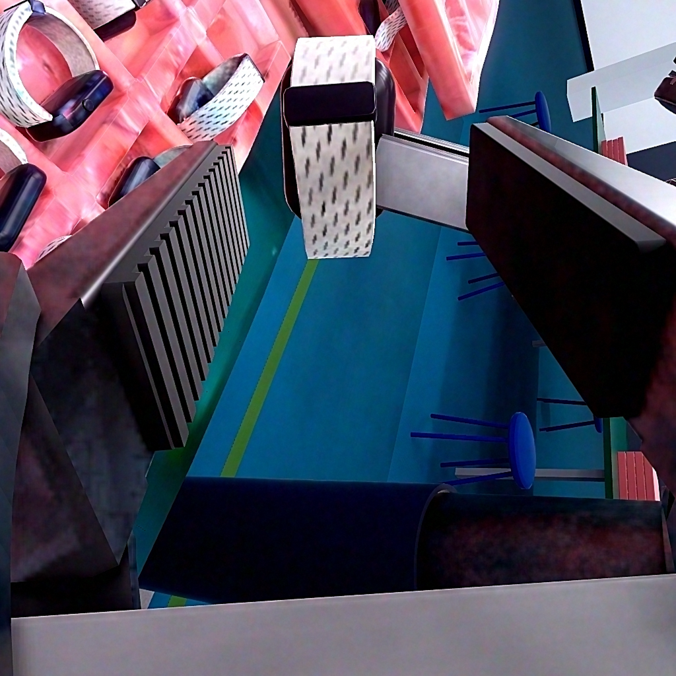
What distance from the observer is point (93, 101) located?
0.289 meters

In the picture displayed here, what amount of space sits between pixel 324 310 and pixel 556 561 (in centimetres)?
147.5

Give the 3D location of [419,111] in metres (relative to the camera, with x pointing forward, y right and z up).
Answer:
(0.564, 0.086, 0.240)

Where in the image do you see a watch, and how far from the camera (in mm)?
(236, 85), 368 mm

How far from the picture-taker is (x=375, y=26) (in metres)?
0.504

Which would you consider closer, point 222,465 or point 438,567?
point 438,567

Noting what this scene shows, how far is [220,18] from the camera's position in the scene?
455 mm

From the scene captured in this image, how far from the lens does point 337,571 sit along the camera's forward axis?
592 millimetres

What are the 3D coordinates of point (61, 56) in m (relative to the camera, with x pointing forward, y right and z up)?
(0.316, -0.164, 0.167)

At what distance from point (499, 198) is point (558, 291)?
2.7 centimetres

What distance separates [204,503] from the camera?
0.747m

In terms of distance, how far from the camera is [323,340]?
6.176 ft

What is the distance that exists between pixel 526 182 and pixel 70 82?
0.309 metres

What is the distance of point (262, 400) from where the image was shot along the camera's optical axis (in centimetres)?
157.2

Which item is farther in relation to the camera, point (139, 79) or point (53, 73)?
point (139, 79)

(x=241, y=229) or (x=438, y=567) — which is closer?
(x=241, y=229)

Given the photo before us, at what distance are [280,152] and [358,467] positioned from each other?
1.597 m

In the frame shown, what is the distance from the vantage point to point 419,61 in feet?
1.990
